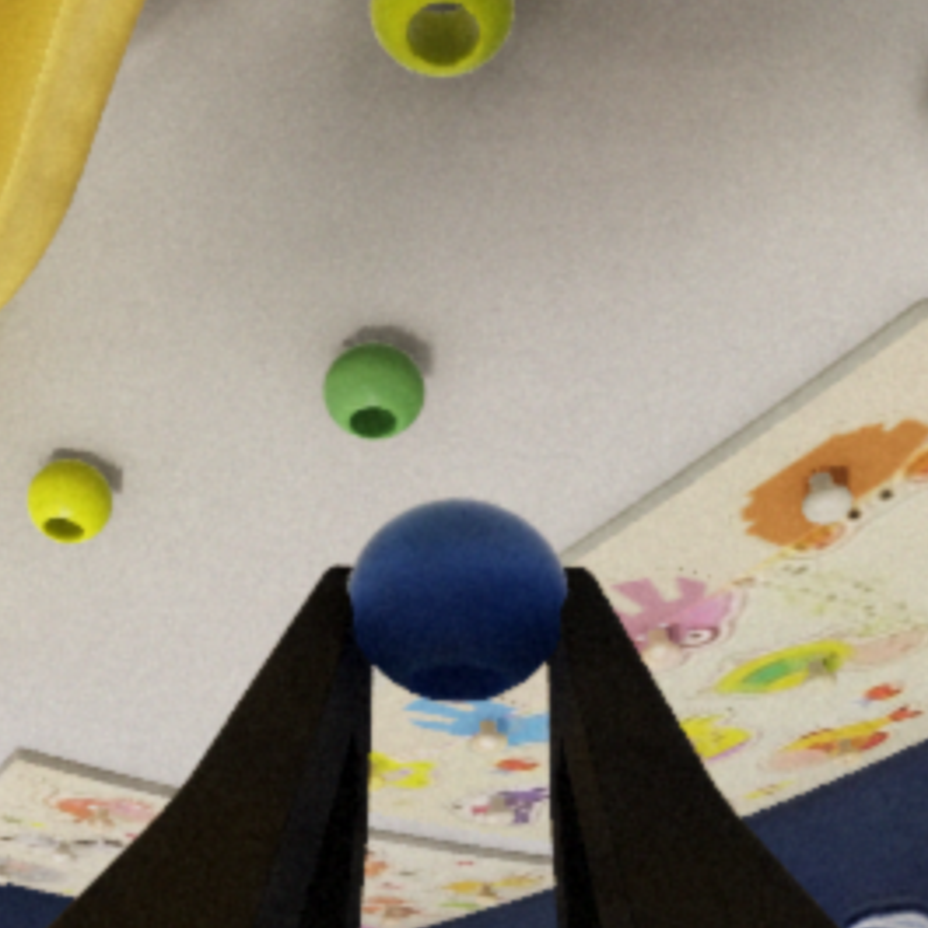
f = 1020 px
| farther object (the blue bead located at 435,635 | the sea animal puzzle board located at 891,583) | The sea animal puzzle board. |
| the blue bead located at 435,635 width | 17 millimetres. |
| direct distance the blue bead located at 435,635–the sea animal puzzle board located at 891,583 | 223 millimetres. |
